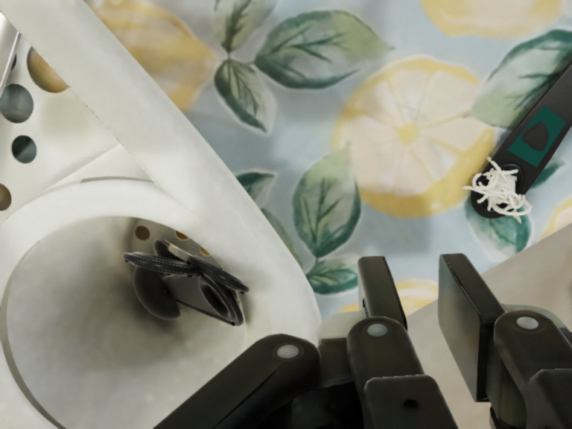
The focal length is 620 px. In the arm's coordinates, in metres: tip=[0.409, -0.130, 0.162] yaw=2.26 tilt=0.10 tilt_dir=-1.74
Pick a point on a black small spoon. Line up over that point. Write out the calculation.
Black small spoon: at (548, 128)
Spot straight below the gripper: (375, 179)
Offset right in the picture ≈ 0.078 m
Offset up in the picture ≈ 0.022 m
Picture right, in the arm's axes = (cos(yaw), sin(yaw)) = (cos(2.26), sin(2.26)) = (-0.636, 0.772)
Picture up, in the arm's axes = (-sin(yaw), cos(yaw)) = (-0.772, -0.636)
Move = offset right × picture right + offset up × picture up = 0.078 × (-0.636, 0.772) + 0.022 × (-0.772, -0.636) = (-0.067, 0.046) m
Goal = tip + move = (0.409, -0.130) + (-0.067, 0.046) = (0.342, -0.084) m
Length of the move = √((-0.067)² + 0.046²) = 0.081 m
Lined up before the move (within 0.02 m)? 0.081 ≥ 0.02, so no
